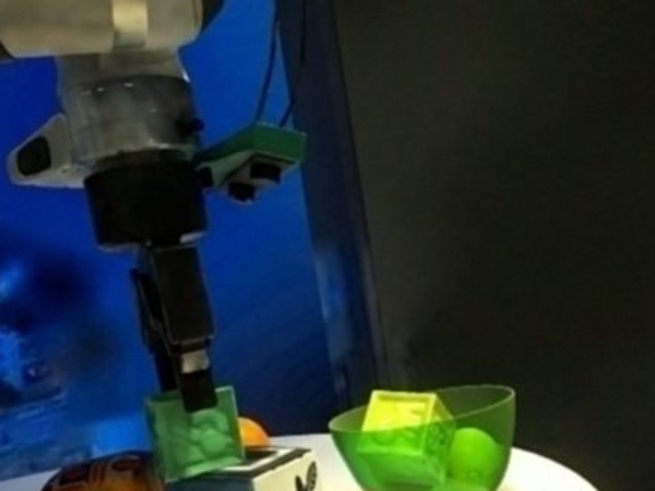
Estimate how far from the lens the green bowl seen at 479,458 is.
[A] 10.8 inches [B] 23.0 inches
[B] 23.0 inches
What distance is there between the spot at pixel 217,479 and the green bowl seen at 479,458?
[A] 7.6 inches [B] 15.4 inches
[A] 7.6 inches
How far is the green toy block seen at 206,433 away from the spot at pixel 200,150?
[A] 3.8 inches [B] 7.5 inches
[B] 7.5 inches
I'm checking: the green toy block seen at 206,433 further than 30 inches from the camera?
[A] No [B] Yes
[A] No
